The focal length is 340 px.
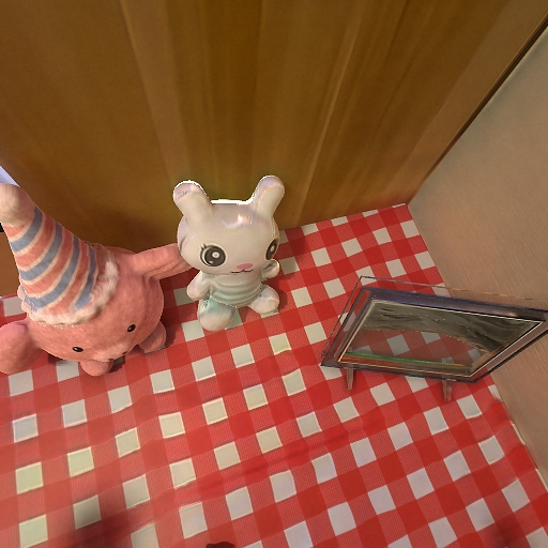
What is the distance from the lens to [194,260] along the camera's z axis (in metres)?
0.37

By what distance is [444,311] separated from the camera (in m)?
0.34

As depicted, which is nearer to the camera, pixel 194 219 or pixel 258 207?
pixel 194 219

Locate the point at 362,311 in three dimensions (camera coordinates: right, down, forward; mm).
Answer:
(90, 39, 349)

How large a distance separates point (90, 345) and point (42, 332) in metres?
0.04

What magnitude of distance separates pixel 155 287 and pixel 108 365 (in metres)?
0.12

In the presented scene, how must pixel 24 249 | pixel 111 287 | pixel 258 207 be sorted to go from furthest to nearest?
pixel 258 207, pixel 111 287, pixel 24 249

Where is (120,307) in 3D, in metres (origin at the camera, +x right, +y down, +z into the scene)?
(-0.154, 0.034, 0.342)

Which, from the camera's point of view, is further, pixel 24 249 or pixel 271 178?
pixel 271 178

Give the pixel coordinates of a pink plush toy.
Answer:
[95, 310]

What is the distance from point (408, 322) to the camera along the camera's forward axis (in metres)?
0.36

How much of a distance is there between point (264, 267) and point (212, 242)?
0.292 feet

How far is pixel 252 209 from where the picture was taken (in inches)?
14.81

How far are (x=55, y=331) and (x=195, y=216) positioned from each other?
0.17m

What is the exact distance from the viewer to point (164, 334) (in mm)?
427

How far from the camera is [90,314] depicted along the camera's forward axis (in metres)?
0.32

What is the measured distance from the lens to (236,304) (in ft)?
1.38

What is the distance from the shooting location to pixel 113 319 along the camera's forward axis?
34.0cm

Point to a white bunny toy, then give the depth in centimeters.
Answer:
(232, 284), 39.5 centimeters
